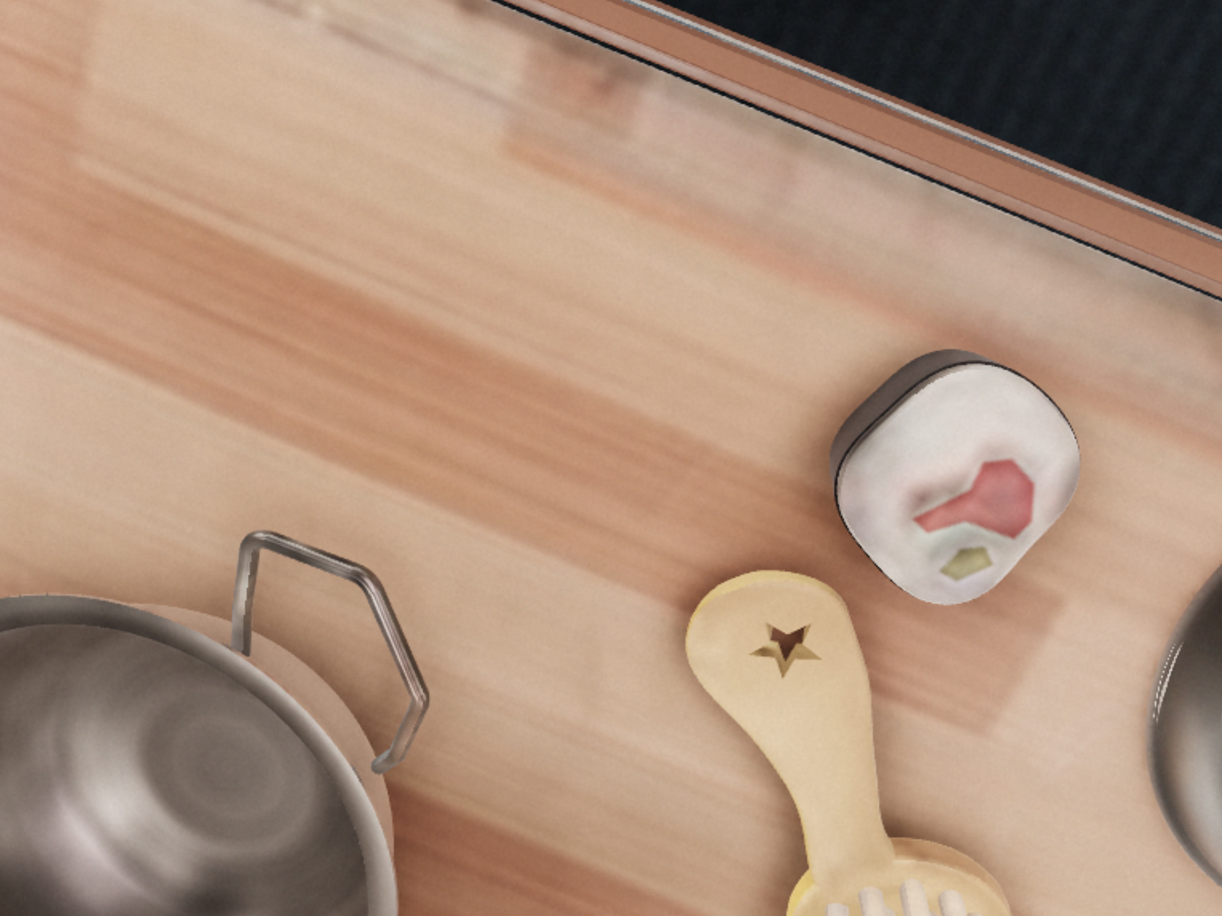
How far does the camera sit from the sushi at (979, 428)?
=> 11.6 cm
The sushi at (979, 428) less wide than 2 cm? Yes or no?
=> No
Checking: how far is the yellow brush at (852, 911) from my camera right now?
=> 15.1 cm
